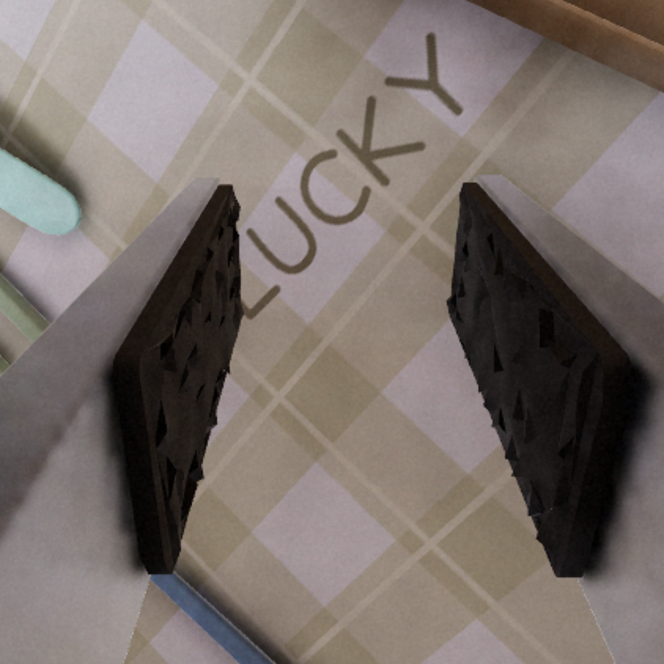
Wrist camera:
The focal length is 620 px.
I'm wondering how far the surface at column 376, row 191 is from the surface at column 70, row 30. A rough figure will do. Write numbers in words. eleven centimetres
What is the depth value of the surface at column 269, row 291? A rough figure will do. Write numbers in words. eighteen centimetres
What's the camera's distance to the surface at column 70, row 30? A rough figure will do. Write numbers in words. eighteen centimetres
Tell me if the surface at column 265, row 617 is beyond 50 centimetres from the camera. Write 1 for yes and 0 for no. 0
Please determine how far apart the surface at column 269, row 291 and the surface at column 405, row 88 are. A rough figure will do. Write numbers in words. seven centimetres
